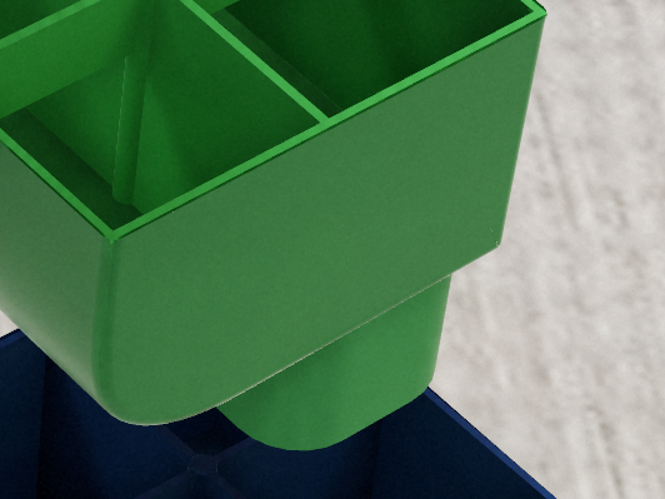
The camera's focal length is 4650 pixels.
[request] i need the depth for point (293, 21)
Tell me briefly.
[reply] About 55.5 centimetres.
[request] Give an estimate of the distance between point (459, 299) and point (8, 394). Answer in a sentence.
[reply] I'd say 11.0 centimetres.
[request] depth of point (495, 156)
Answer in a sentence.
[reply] Its depth is about 52.8 centimetres.
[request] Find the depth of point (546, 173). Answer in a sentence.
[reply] It's 70.8 centimetres away.
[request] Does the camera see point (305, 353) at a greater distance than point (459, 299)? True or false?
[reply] False.
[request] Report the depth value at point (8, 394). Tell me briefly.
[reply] About 59.3 centimetres from the camera.
